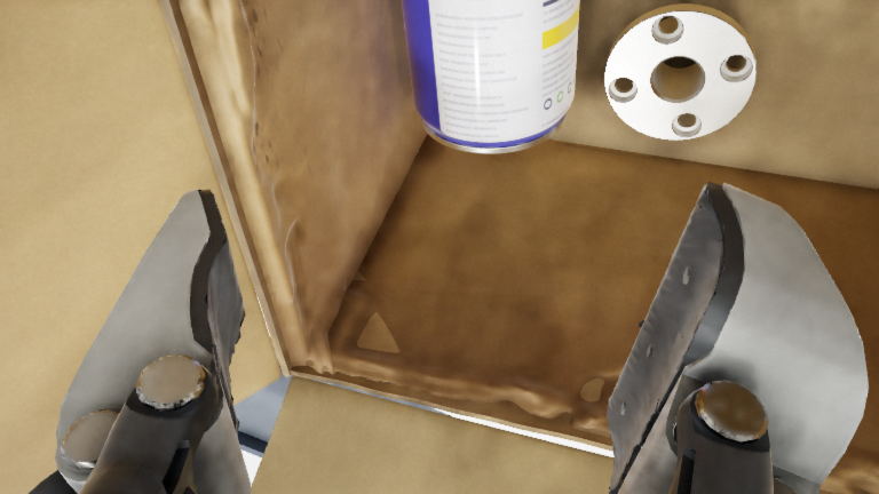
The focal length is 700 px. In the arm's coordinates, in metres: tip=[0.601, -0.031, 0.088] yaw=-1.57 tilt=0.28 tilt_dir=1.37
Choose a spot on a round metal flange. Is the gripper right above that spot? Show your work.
Round metal flange: pixel (728, 88)
Spot straight below the gripper: above the image
Offset right in the image ≈ 0.065 m
Offset up in the image ≈ -0.051 m
Image right, in the arm's axes = (cos(yaw), sin(yaw)) = (cos(-1.57), sin(-1.57)) = (0.001, -1.000)
Image up, in the arm's axes = (-sin(yaw), cos(yaw)) = (1.000, 0.001)
Move = offset right * image right + offset up * image up = 0.065 * (0.001, -1.000) + (-0.051) * (1.000, 0.001) = (-0.051, -0.065) m
New position = tip + move = (0.601, -0.031) + (-0.051, -0.065) = (0.550, -0.096) m
Distance to move = sqrt((-0.051)^2 + (-0.065)^2) = 0.083 m
Lined up (within 0.02 m)? 0.083 >= 0.02, so no
